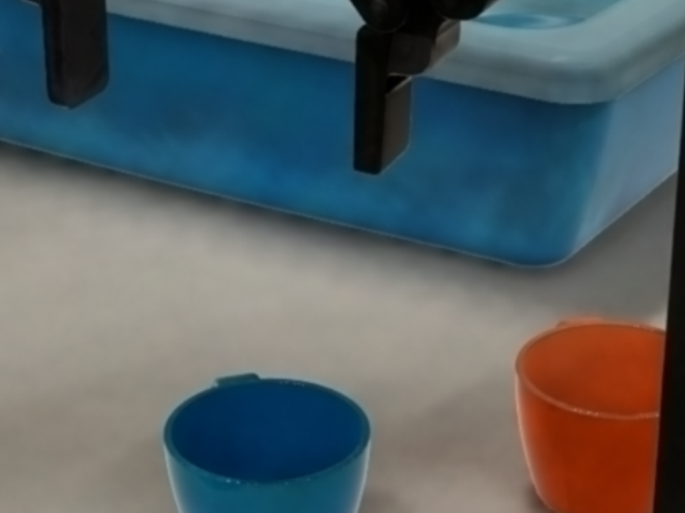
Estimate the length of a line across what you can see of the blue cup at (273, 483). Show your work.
Physical span ≈ 5.5 cm
Endpoints: (166, 467), (360, 496)
Span in pixels = √((360 − 166)² + (496 − 467)²) = 196 px
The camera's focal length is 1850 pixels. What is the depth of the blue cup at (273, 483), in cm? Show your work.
Depth = focal length × physical span / span in pixels = 1850 × 5.5 / 196 = 51.9 cm
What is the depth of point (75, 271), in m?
0.705
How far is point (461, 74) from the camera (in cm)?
64.1
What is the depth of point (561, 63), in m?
0.620
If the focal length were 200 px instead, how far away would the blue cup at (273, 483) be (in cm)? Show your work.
Depth = focal length × physical span / span in pixels = 200 × 5.5 / 196 = 5.6 cm
